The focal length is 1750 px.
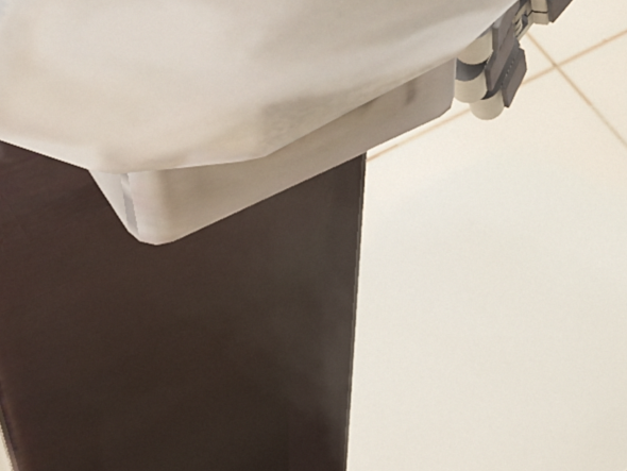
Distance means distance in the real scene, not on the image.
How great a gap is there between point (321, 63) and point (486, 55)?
0.41 m

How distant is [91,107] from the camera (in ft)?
0.84

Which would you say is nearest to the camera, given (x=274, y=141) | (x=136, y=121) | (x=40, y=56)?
(x=40, y=56)

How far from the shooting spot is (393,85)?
28.9cm

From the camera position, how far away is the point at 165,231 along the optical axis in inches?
12.34

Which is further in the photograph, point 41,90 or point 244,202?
point 244,202

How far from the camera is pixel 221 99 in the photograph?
0.27 m

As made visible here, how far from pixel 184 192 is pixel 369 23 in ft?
0.19

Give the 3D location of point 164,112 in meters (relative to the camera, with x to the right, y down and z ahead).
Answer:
(-0.022, -0.019, 0.264)

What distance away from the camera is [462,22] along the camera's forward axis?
0.919 ft

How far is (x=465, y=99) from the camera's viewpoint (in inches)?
27.94

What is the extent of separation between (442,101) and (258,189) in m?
0.04

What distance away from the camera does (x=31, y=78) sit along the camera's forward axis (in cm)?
24.4

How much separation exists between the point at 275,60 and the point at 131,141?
25 mm

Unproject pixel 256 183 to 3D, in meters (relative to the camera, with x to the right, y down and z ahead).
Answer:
(-0.010, -0.009, 0.317)

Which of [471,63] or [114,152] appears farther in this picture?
[471,63]

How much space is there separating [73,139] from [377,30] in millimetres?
49

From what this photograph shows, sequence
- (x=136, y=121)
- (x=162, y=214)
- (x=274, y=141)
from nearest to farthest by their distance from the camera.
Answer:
(x=136, y=121) < (x=274, y=141) < (x=162, y=214)

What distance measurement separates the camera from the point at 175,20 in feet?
0.81

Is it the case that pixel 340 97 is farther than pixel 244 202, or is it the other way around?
pixel 244 202

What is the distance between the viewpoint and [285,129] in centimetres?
28.3

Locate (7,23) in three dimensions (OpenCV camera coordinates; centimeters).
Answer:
(-4.1, -2.8, 23.5)
